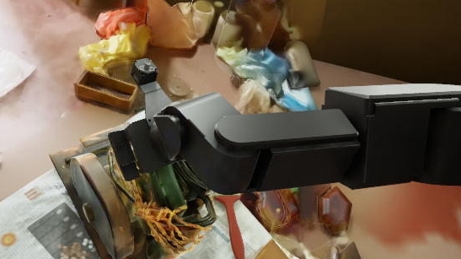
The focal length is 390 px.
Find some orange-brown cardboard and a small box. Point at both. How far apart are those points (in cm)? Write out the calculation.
Orange-brown cardboard: pixel (161, 18), depth ≈ 216.5 cm
Small box: pixel (104, 83), depth ≈ 192.2 cm
Gap across the image ≈ 46.2 cm
Depth gap = 216.5 - 192.2 = 24.3 cm
Straight-line distance = sqrt(gap across the image^2 + depth gap^2) = sqrt(46.2^2 + 24.3^2) = 52.2 cm
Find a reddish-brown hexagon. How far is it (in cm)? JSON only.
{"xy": [337, 204], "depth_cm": 170.6}
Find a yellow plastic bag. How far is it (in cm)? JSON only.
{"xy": [102, 52], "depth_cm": 198.5}
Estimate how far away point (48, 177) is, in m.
0.72
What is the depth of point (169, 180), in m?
0.56
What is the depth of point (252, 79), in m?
2.12
